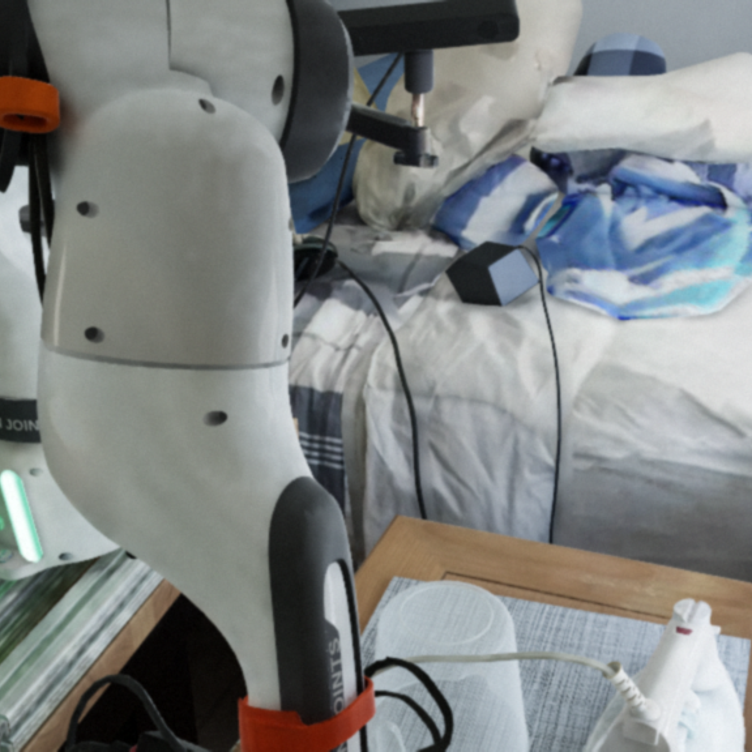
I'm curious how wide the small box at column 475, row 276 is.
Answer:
Just about 10 cm.
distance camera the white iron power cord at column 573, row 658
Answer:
It's 83 cm away.
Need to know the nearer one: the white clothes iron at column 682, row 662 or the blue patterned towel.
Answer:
The closer one is the white clothes iron.
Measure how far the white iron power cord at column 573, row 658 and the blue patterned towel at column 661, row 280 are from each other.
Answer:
Just about 98 cm.
